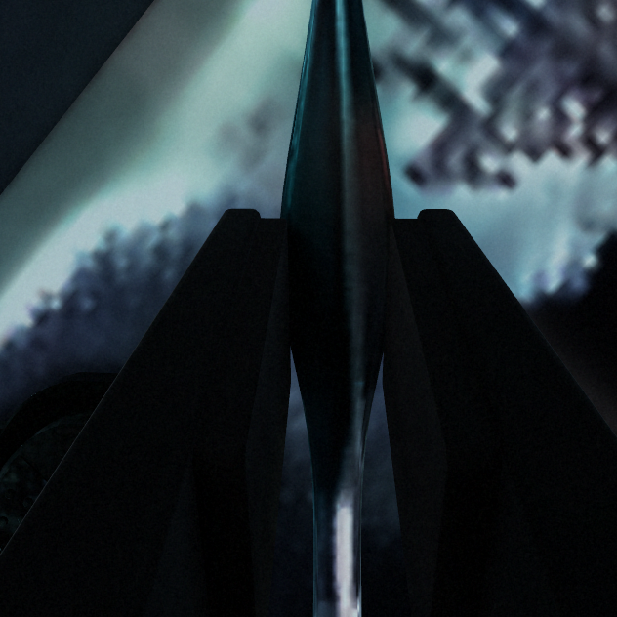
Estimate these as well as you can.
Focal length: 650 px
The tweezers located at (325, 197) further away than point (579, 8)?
nope
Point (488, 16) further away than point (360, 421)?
yep
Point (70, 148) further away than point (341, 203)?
yep
